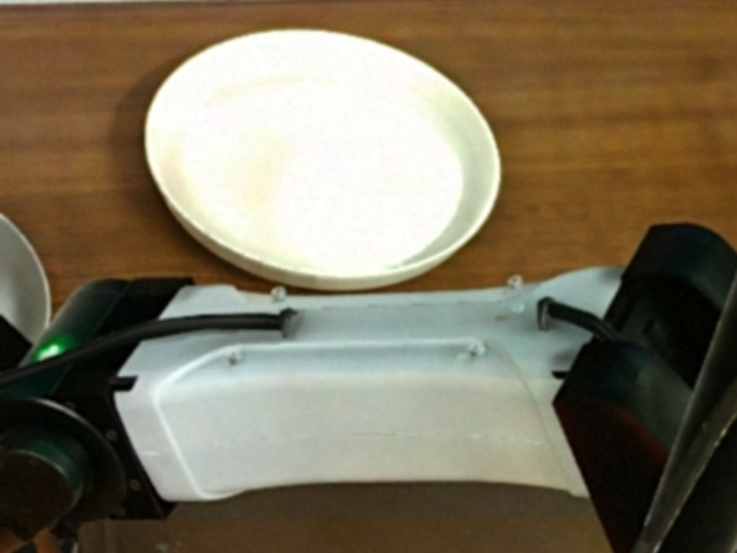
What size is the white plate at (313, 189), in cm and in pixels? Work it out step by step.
Actual size ~ 18.3 cm
Edges: (147, 160), (497, 160)
Size in the image = 497 - 147 = 350 px
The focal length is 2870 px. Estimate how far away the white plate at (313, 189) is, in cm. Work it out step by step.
Depth = focal length * actual size / size in the image = 2870 * 18.3 / 350 = 150.1 cm
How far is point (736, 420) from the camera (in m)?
0.671
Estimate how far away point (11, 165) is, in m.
1.474
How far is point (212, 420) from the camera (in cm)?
96.9
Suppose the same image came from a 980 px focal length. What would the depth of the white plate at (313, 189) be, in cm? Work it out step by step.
Depth = focal length * actual size / size in the image = 980 * 18.3 / 350 = 51.2 cm
